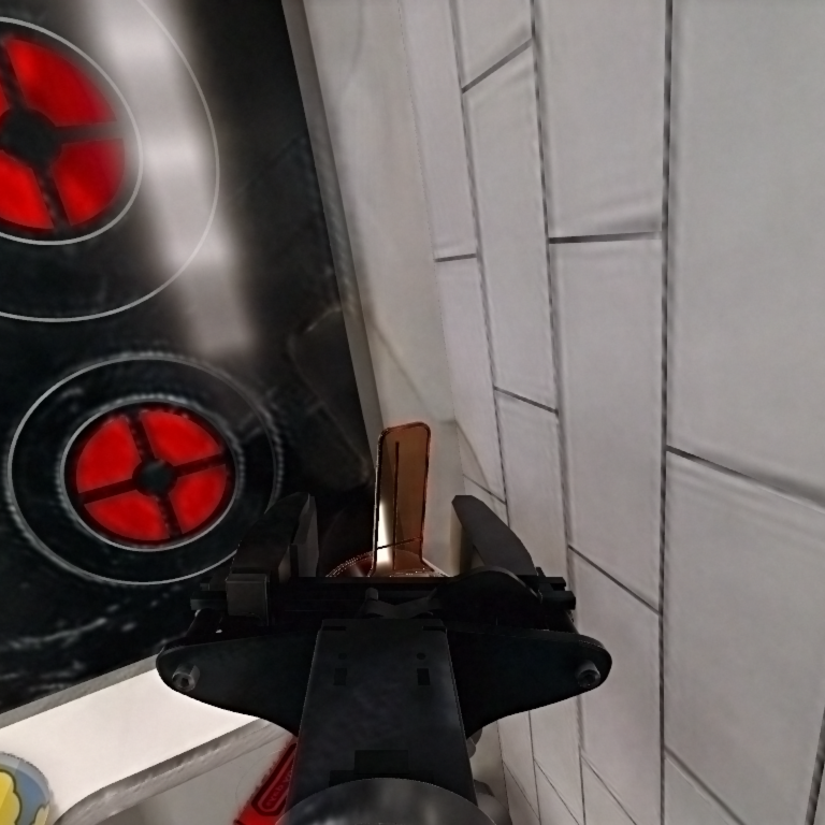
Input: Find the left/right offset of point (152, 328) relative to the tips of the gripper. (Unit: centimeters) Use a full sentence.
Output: The horizontal offset in the image from the tool tip to point (152, 328) is 8.1 centimeters to the left.
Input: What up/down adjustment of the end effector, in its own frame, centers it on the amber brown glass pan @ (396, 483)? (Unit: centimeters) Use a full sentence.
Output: The gripper's vertical error to the amber brown glass pan @ (396, 483), expressed in its own frame, is 1.4 centimeters up.
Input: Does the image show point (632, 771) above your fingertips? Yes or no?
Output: No.
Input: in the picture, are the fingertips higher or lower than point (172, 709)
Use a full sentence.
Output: The fingertips are higher in the picture.
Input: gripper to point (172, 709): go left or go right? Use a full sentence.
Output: For alignment with point (172, 709), the direction of travel is left.
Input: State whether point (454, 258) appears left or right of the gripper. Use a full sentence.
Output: Point (454, 258) is positioned to the gripper's right.
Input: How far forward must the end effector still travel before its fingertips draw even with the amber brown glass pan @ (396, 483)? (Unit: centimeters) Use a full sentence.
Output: Projected onto the approach axis, the distance from the fingertips to the amber brown glass pan @ (396, 483) comes to 0.6 centimeters.
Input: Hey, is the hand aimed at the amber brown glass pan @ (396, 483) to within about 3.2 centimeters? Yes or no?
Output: Yes.
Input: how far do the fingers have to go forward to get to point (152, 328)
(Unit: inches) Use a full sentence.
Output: The approach-axis offset between the TCP and point (152, 328) is 0.5 inches.
